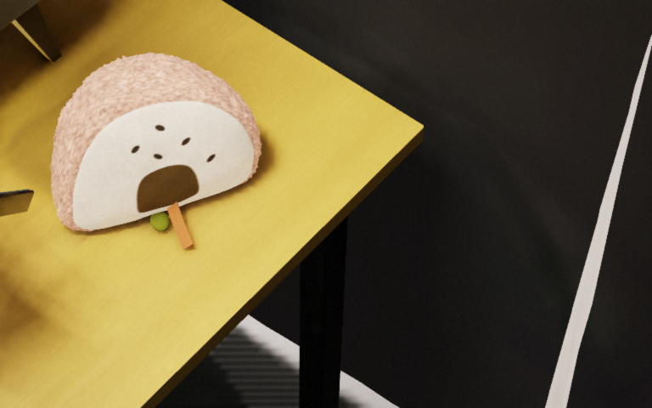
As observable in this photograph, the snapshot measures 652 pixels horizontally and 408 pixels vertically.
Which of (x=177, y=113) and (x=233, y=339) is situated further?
(x=233, y=339)

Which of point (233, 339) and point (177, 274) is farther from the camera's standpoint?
point (233, 339)

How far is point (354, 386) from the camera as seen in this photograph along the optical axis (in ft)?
7.501

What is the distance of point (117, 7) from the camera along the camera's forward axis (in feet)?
5.640

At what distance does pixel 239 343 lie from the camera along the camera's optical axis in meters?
2.328

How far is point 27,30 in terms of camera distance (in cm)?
161.0

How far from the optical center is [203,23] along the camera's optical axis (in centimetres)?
170.6

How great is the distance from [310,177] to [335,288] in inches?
8.49

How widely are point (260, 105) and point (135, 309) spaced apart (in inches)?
11.51

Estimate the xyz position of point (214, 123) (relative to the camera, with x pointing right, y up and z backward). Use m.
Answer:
(-0.112, 0.081, -1.487)

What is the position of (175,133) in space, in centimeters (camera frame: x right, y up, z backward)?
(-15.1, 7.0, -147.6)

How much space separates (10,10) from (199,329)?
389mm

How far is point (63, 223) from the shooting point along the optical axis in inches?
59.66

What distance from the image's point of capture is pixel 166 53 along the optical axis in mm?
1677

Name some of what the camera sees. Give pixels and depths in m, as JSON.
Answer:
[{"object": "pink plush toy", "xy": [118, 132], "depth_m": 1.459}]

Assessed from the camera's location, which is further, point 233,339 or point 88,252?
point 233,339

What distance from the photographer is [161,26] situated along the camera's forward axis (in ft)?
5.584

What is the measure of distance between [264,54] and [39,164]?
0.286m
